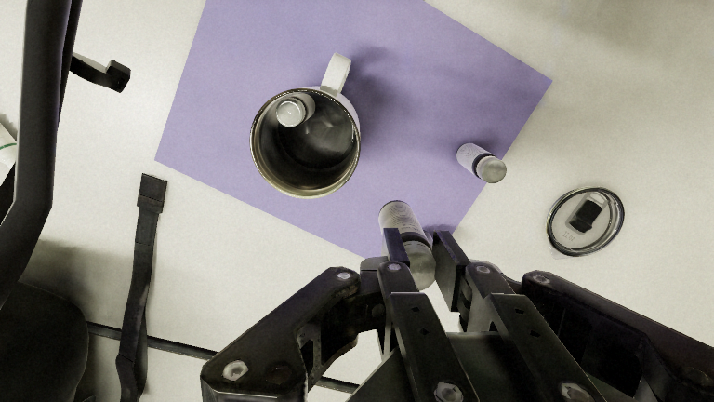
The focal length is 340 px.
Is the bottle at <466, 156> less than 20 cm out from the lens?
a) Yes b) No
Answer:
b)
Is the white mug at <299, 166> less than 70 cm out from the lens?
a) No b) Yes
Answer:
b)
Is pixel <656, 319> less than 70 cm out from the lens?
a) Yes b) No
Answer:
a)
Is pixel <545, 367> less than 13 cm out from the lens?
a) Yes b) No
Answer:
a)
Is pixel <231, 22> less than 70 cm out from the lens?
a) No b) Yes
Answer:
b)
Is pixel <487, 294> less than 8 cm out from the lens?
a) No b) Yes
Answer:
a)
